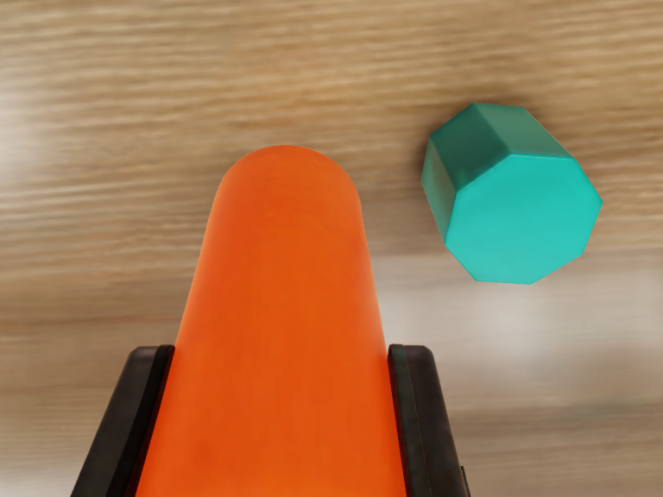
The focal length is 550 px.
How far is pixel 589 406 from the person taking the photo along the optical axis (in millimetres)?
235

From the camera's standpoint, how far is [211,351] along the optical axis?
7.1cm

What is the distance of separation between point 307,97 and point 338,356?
0.109 metres

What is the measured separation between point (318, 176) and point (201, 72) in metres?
0.067

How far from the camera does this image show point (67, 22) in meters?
0.150

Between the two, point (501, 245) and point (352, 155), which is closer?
point (501, 245)

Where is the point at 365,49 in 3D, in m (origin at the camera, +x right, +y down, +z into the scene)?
(0.010, -0.057, 0.155)

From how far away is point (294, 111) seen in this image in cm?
16.5

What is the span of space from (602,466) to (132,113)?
0.826 ft

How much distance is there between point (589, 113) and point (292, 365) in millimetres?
141

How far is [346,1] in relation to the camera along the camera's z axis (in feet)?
0.488

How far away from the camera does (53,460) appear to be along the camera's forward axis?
0.248 meters

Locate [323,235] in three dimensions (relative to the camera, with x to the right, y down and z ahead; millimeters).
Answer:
(-1, -2, 95)

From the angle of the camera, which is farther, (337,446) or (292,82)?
(292,82)

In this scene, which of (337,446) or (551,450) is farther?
(551,450)

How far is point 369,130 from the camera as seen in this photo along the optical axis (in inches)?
6.62

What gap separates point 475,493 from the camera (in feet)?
0.873

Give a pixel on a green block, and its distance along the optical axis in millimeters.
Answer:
(534, 215), 138 millimeters
